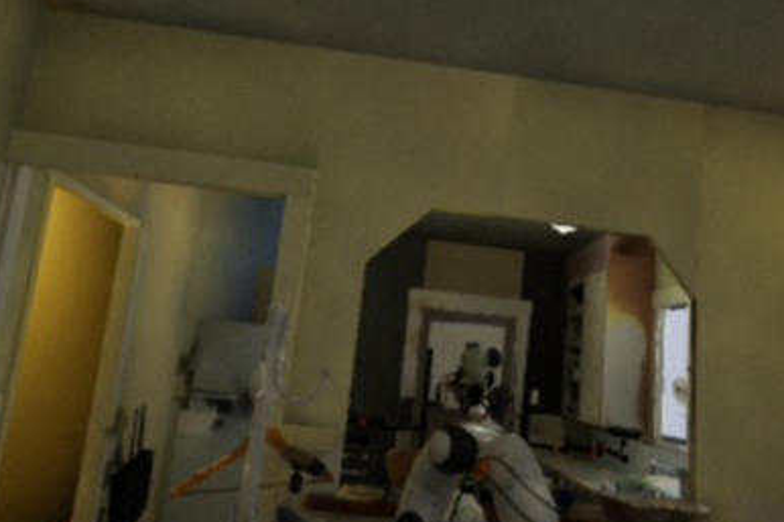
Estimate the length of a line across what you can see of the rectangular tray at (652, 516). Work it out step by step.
True size: about 33.5 cm
Edges: (597, 498), (704, 519)
Size in the image = sqrt((704 - 597)^2 + (519 - 498)^2) = 109 px
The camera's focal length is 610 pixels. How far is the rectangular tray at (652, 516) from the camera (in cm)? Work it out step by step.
Depth = focal length * true size / size in the image = 610 * 33.5 / 109 = 187.5 cm
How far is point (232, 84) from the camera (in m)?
2.08
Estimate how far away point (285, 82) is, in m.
2.10
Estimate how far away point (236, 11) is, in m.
1.95
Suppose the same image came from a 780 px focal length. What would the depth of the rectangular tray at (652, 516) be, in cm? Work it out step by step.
Depth = focal length * true size / size in the image = 780 * 33.5 / 109 = 239.7 cm
